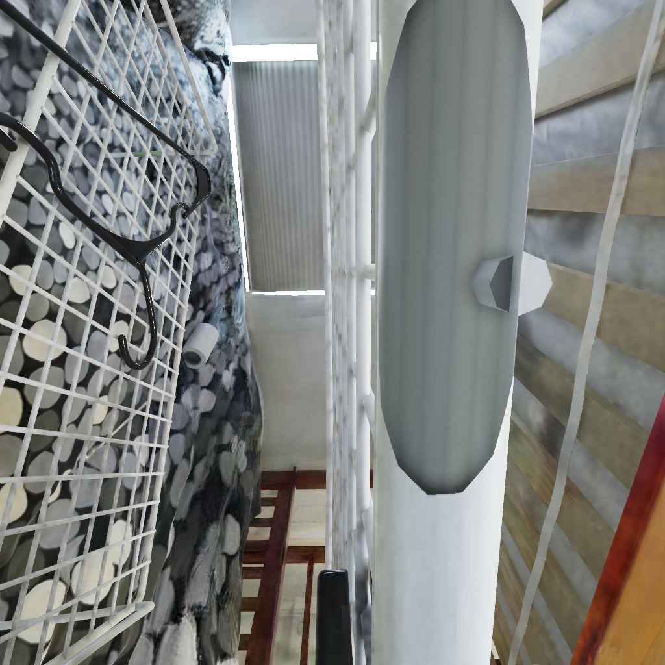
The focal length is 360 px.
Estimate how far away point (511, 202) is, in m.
0.017
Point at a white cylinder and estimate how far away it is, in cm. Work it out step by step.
Pixel: (209, 336)
Opposite edges: (194, 329), (216, 341)
Apparent size = √((216 − 194)² + (341 − 329)²) = 25 px
Real size ≈ 5.9 cm
Depth = focal length × real size / apparent size = 360 × 5.9 / 25 = 85.0 cm
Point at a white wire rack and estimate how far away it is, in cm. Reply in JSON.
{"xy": [84, 645], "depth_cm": 25.9}
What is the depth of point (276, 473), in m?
1.604
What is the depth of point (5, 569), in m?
0.363
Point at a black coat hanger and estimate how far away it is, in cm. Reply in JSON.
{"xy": [128, 250], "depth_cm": 30.8}
